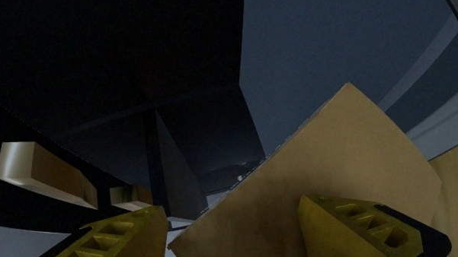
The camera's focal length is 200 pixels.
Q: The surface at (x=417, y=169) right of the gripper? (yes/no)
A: yes
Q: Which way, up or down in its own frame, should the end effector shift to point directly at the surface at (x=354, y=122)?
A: up
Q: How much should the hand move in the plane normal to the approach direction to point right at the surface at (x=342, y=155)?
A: right 0.069m, up 0.017m
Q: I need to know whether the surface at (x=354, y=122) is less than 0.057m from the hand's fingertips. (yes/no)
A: no
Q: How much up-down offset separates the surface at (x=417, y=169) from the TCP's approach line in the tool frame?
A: up 0.012m
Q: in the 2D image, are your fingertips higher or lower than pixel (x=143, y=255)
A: higher
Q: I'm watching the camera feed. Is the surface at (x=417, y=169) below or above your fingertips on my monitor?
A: above
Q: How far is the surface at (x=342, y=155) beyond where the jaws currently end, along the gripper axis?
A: 0.024m
